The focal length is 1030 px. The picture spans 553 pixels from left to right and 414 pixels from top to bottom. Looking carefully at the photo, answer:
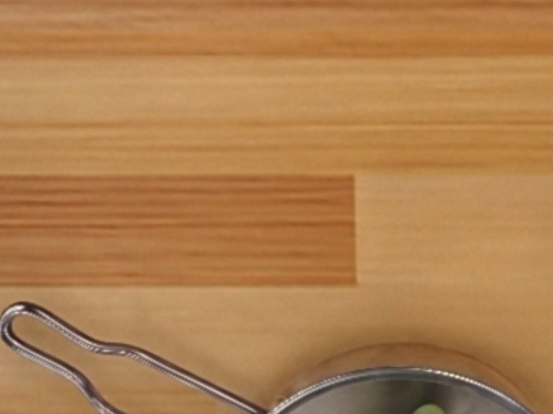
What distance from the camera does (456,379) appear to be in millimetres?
241

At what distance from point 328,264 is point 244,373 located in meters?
0.040

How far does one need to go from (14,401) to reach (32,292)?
0.033 metres

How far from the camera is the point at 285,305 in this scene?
0.899 ft

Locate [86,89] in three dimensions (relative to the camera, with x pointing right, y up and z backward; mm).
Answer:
(-47, 29, -265)

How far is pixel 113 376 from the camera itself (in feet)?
0.939

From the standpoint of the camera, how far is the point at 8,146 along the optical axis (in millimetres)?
272

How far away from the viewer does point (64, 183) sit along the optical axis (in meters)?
0.272

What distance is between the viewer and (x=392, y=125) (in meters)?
0.257

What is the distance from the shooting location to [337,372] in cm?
25.8

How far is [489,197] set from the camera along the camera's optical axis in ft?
0.848

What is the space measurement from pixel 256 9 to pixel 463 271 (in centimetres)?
8.5

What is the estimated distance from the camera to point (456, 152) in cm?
25.7

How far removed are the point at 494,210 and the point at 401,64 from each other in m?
0.044

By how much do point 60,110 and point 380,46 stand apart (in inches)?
3.23

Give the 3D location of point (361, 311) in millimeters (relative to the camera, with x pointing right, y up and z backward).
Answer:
(23, -28, -272)

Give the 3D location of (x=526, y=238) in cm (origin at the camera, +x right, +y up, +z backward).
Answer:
(6.4, -0.8, -26.0)

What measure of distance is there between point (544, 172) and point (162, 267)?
0.103m
